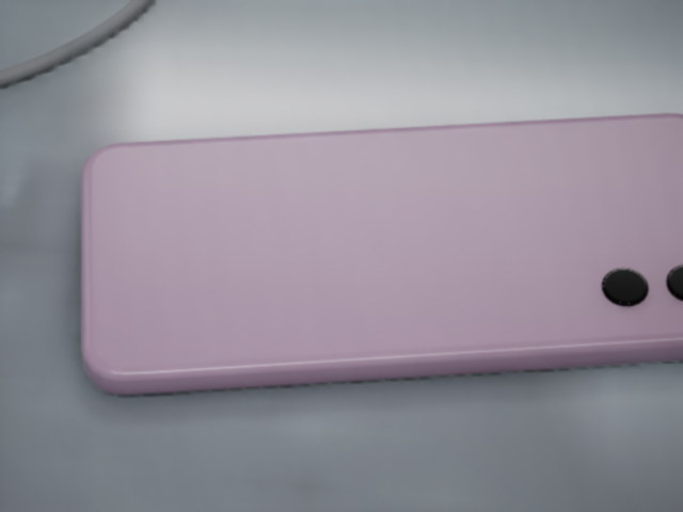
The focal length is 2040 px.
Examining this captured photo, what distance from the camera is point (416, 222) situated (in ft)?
1.466

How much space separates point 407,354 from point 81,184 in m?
0.086

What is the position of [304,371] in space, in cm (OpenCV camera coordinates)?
(-0.8, 2.4, 42.4)

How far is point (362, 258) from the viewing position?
440 mm

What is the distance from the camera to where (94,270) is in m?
0.438

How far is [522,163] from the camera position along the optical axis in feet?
1.502

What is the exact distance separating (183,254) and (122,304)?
1.8cm

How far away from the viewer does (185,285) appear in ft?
1.428

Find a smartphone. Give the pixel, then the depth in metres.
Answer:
[379,237], 0.444 metres

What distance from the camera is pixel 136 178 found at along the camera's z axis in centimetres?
45.4

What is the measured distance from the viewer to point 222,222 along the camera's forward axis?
1.464ft

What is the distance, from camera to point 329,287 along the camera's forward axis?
435 mm

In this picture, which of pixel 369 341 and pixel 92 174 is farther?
pixel 92 174

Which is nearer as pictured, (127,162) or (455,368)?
(455,368)

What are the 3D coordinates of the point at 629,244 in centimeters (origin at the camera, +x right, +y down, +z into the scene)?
(6.3, -0.2, 44.4)

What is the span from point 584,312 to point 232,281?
75mm

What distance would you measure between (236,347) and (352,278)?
3.0cm
